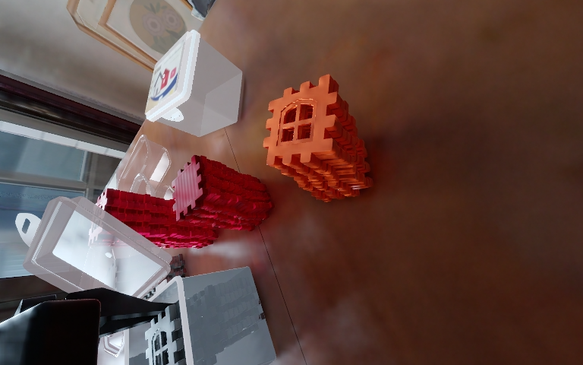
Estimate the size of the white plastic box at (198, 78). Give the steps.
True size ≈ 14.5 cm
Opposite edges: (187, 132), (206, 42)
Size in pixels = √((206 − 187)² + (132 − 42)²) = 92 px
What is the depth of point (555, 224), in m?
0.114
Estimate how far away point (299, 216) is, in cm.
21.6
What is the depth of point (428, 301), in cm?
14.0
